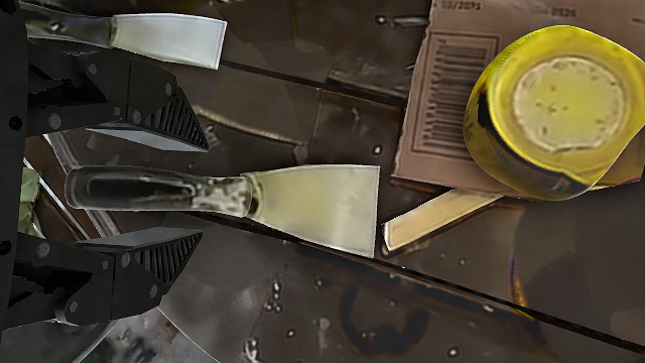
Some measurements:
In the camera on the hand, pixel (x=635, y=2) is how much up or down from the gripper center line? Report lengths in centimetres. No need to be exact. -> 10 up
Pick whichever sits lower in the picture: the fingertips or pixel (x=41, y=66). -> the fingertips
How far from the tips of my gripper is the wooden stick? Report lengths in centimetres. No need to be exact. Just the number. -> 15
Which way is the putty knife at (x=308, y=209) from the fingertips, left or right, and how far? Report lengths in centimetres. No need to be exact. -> 7 right
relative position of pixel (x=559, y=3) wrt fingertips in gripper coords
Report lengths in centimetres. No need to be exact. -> 22 right, 11 up, 1 forward
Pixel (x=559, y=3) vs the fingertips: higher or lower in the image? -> higher
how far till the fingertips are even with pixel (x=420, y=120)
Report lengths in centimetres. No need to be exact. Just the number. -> 2
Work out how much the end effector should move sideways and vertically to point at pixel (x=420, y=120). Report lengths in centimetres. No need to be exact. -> 14 right, 4 up
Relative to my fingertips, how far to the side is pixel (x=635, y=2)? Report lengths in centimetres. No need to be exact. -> 26 right
